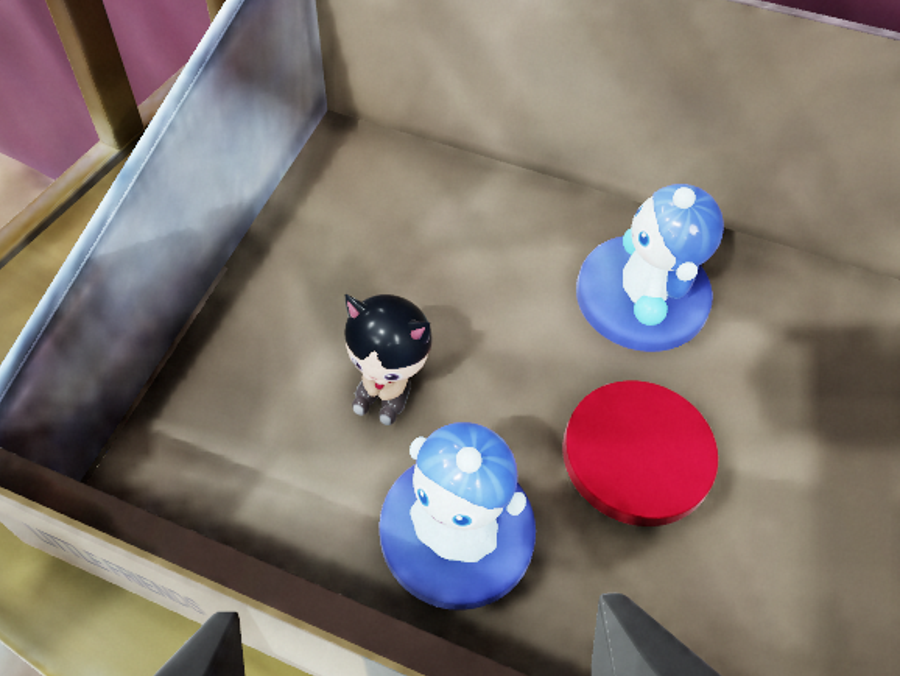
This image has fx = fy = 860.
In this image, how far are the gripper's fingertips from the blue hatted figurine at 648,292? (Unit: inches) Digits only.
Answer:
7.5
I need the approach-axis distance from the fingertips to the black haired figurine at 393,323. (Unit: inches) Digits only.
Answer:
5.4
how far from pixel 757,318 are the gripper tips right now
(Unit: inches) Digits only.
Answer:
8.7
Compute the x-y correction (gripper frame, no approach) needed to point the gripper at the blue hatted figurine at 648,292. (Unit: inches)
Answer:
3.1 to the right / 0.8 down
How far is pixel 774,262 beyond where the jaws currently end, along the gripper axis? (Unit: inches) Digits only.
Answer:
7.9
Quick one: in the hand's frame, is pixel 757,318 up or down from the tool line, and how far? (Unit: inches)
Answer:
1.4 down
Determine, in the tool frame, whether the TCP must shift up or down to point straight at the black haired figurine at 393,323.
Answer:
down
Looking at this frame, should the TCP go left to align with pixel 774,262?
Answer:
No.
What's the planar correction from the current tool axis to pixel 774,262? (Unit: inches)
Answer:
5.2 to the right / 0.9 down
